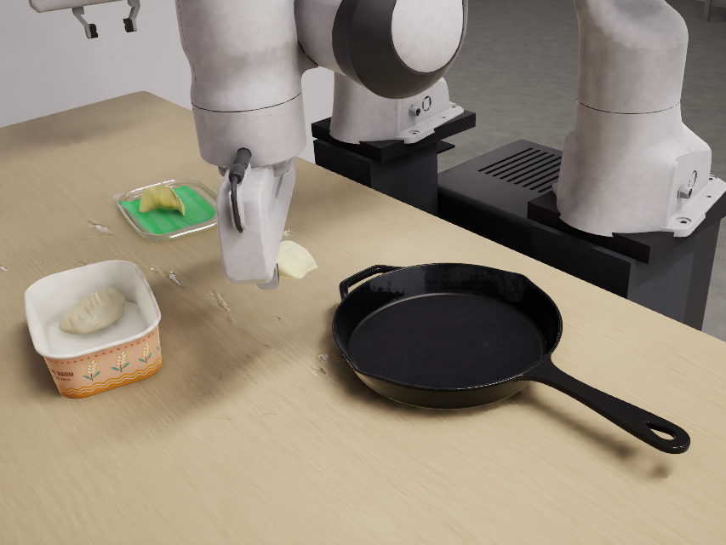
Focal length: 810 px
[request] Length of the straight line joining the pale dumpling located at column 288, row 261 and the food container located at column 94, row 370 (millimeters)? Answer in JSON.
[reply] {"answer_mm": 205}
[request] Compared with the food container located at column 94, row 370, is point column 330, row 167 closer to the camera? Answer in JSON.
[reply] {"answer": false}
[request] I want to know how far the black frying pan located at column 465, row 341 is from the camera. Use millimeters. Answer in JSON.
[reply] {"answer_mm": 782}
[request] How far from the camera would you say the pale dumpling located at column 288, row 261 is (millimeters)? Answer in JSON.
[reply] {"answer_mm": 716}
